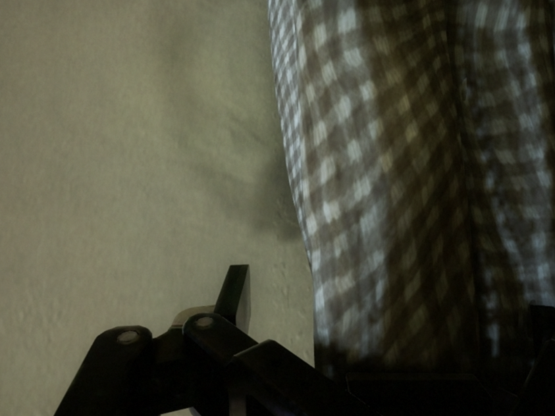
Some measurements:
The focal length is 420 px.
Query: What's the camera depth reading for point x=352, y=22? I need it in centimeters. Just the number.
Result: 10.4
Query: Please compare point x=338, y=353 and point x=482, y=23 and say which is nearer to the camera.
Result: point x=338, y=353
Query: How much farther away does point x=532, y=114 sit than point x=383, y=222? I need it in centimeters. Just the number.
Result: 2.7
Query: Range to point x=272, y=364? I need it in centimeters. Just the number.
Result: 8.9
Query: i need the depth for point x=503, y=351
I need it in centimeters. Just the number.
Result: 11.4
